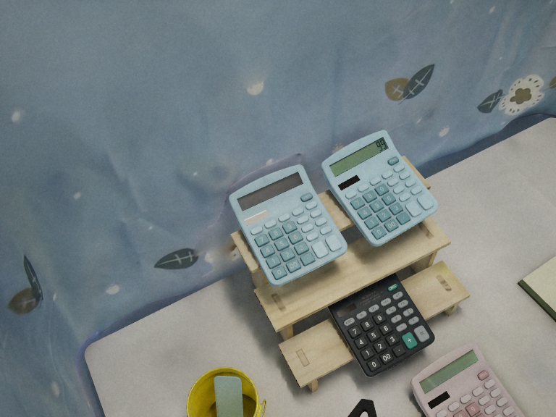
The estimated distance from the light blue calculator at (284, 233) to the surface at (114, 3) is 38 centimeters.
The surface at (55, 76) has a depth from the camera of 49 centimeters.
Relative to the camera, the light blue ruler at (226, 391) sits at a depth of 71 centimeters.
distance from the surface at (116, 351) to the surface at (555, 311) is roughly 71 centimeters
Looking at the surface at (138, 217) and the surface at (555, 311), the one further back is the surface at (555, 311).
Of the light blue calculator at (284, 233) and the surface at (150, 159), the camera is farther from the light blue calculator at (284, 233).
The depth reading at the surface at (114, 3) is 46 centimeters.
